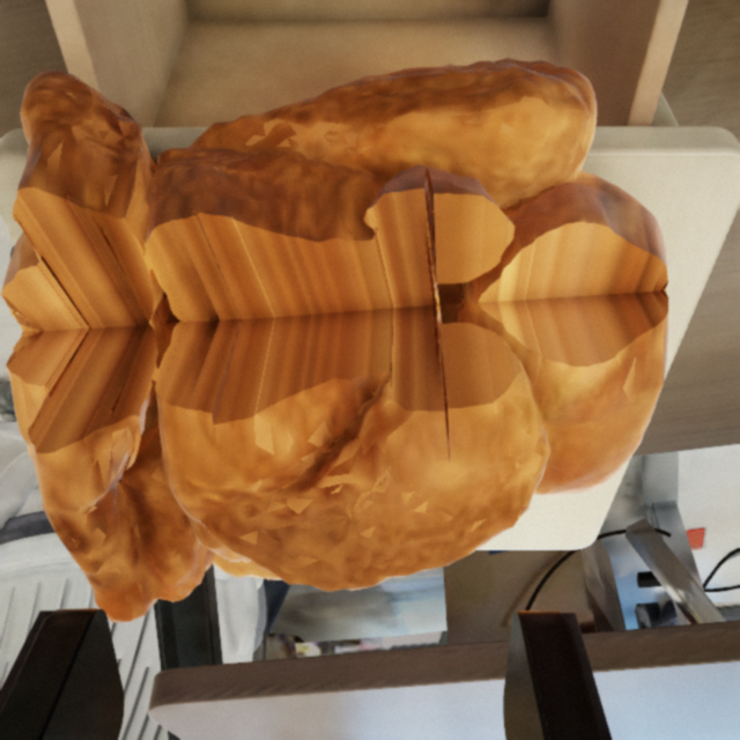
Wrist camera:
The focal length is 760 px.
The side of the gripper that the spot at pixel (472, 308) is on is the right.
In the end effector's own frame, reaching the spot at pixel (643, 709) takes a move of 13cm right, 20cm down and 14cm forward.
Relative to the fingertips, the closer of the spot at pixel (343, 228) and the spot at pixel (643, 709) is the spot at pixel (343, 228).
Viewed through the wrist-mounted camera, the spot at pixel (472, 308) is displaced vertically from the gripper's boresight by 3cm up.
